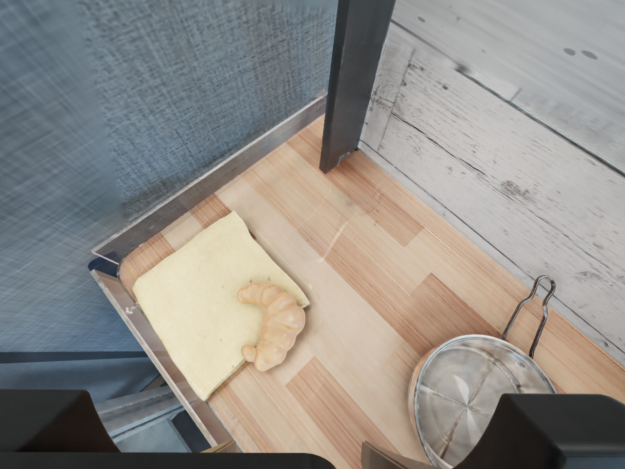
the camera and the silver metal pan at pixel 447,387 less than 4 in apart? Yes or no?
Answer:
no
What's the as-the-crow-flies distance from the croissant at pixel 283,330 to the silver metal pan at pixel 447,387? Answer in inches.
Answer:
5.1 in
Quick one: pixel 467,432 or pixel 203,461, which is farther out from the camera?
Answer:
pixel 467,432
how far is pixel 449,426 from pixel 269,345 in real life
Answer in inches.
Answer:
5.5 in
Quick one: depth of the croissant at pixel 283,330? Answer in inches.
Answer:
7.8 in
